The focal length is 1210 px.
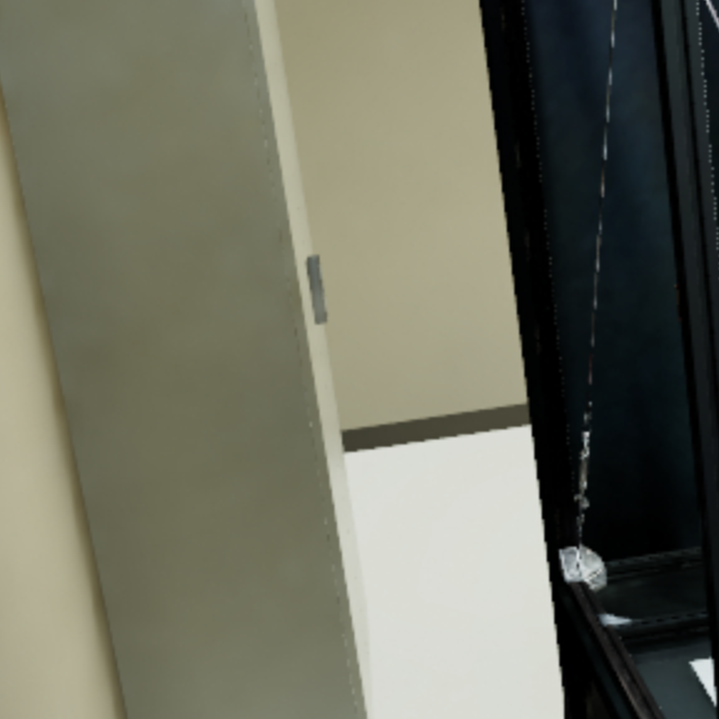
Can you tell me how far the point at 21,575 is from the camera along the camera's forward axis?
1.95 m

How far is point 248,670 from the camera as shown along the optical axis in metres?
2.35

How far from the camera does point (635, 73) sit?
1218 millimetres

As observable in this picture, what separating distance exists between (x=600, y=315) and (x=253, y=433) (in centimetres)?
112.2

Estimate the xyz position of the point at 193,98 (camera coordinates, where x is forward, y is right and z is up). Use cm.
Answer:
(217.5, -28.7, 45.8)

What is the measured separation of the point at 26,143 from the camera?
2185mm

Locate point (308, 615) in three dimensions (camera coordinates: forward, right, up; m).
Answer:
(2.338, -0.096, -0.492)

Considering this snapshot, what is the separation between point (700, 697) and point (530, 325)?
1.423 ft

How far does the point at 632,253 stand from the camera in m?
1.25

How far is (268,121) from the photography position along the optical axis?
2.19m

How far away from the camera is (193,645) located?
2.35 metres

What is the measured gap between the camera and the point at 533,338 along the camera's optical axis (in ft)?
4.18

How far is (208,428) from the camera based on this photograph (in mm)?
2274

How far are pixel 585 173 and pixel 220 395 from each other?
1.16 meters

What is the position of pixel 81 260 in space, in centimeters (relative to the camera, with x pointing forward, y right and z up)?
(222.0, -49.0, 17.5)
